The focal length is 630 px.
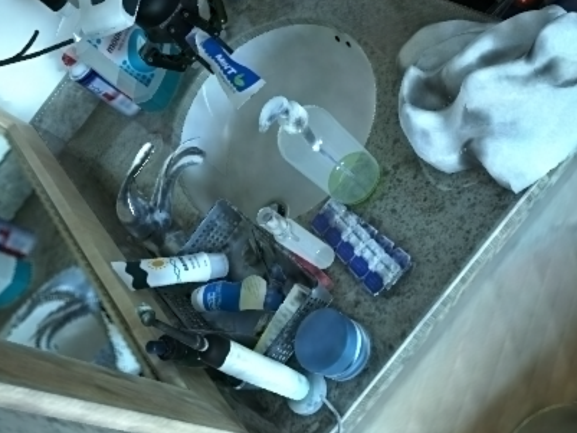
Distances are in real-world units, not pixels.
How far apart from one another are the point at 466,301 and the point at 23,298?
0.496 m

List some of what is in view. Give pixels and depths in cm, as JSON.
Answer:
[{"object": "electric toothbrush", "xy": [248, 363], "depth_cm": 61.7}, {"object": "clear soap pump bottle", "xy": [337, 163], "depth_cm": 71.5}, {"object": "white tube", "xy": [143, 275], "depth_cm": 79.8}, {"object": "blue jar", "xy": [328, 328], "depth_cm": 67.0}]

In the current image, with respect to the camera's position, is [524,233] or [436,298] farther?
[524,233]

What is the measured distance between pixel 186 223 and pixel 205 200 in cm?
9.8

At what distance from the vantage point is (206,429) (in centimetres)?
58.9

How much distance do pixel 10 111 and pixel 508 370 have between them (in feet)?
3.282

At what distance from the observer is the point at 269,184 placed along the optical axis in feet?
3.650

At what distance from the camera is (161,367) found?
0.663 metres

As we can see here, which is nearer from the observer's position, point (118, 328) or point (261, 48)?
point (118, 328)

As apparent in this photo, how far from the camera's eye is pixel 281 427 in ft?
2.347

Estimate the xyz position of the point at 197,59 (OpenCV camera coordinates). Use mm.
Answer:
(-122, -212, 864)

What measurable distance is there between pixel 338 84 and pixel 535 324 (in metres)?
0.486

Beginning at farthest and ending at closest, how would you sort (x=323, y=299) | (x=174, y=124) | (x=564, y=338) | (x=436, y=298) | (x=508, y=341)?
(x=174, y=124) → (x=564, y=338) → (x=508, y=341) → (x=323, y=299) → (x=436, y=298)

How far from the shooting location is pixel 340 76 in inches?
40.41

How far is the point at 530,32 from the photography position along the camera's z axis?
2.223ft

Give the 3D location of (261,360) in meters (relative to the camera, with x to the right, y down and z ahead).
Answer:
(-0.028, 0.146, 0.637)

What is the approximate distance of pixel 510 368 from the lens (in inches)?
36.92

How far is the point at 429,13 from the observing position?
848 millimetres
